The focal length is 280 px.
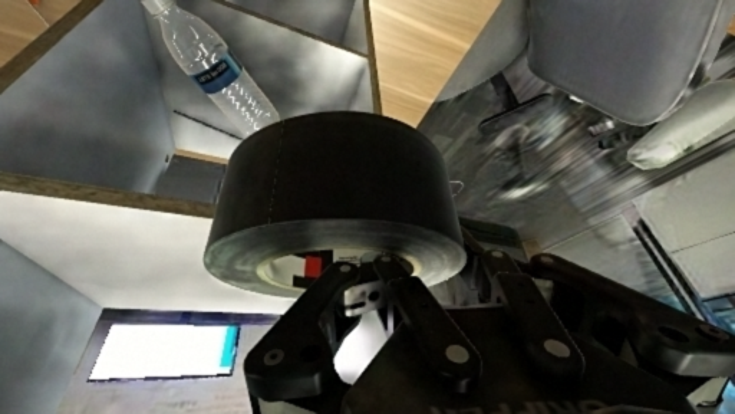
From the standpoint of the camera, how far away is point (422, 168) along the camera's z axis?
0.375 feet

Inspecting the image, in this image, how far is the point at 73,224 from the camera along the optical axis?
0.197m

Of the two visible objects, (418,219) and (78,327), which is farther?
(78,327)

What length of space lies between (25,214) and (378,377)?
0.852 feet

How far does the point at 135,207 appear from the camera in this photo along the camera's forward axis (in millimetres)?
184

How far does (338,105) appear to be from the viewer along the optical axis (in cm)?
47.5

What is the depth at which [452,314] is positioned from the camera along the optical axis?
0.092 meters

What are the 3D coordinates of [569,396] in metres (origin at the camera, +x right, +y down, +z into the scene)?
(0.047, 0.044, 0.064)

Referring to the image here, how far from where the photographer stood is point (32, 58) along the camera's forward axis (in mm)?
212

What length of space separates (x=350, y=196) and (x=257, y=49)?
0.398m

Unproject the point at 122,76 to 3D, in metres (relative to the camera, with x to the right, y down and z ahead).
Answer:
(-0.288, -0.153, 0.325)

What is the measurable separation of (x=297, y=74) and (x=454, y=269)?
1.301 ft

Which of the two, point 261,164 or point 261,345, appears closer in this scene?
point 261,345

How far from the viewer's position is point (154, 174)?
461mm

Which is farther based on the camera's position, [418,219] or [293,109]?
[293,109]

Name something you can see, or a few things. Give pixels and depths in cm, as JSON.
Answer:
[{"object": "tape roll", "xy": [302, 223], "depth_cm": 9.0}, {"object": "clear plastic water bottle", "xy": [249, 104], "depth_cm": 39.9}]

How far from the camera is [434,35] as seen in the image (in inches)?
26.99

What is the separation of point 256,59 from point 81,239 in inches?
12.22
